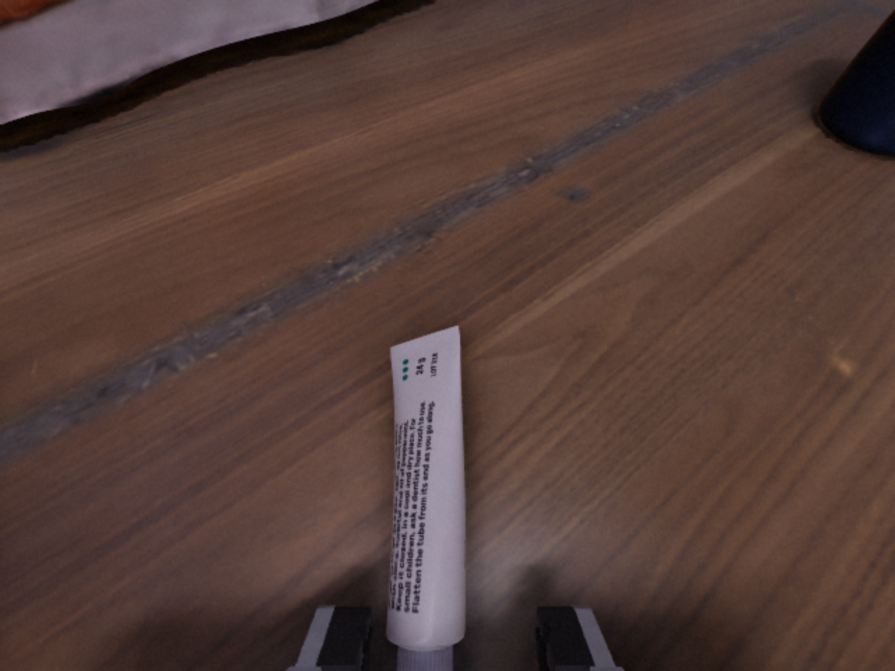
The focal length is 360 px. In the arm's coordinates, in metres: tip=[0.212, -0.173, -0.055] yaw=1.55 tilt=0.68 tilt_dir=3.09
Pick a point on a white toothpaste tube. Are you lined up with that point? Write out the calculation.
White toothpaste tube: at (423, 540)
Where the gripper would land if it went straight down: (451, 606)
Error right in the image ≈ -0.010 m
Error up in the image ≈ 0.021 m
Image right, in the arm's axes = (cos(yaw), sin(yaw)) = (cos(1.55), sin(1.55)) = (0.021, 1.000)
Image up, in the arm's axes = (-sin(yaw), cos(yaw)) = (-1.000, 0.021)
Move = error right × image right + error up × image up = -0.010 × (0.021, 1.000) + 0.021 × (-1.000, 0.021) = (-0.021, -0.010) m
Target = tip + move = (0.212, -0.173) + (-0.021, -0.010) = (0.191, -0.183) m
Length of the move = √((-0.021)² + (-0.010)²) = 0.023 m
Lined up (within 0.02 m)? 0.023 ≥ 0.02, so no
